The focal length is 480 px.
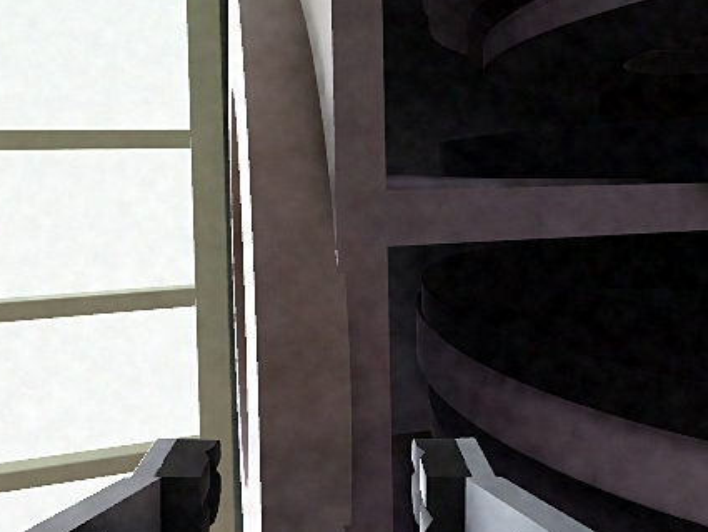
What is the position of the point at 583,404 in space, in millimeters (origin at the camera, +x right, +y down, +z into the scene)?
(108, 61, 248)

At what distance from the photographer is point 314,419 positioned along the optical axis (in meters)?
0.154

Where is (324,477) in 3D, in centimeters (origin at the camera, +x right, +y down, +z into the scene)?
(-1.0, 6.1, 16.0)

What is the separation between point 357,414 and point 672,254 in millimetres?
454

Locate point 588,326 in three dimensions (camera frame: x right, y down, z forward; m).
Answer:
(0.130, 0.029, 0.284)

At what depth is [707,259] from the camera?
462 millimetres

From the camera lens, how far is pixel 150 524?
0.105 meters

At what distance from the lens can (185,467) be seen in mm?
109

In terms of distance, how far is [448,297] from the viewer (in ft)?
1.130

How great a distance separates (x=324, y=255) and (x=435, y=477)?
67 mm

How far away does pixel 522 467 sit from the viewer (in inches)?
12.34

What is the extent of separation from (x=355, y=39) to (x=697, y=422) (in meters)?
0.209

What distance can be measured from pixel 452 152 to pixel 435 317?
0.117 m

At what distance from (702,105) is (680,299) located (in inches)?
9.64

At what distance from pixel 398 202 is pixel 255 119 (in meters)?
0.054

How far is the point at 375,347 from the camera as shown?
0.160m

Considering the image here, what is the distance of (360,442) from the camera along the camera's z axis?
0.164 meters

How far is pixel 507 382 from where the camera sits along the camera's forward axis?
0.941ft
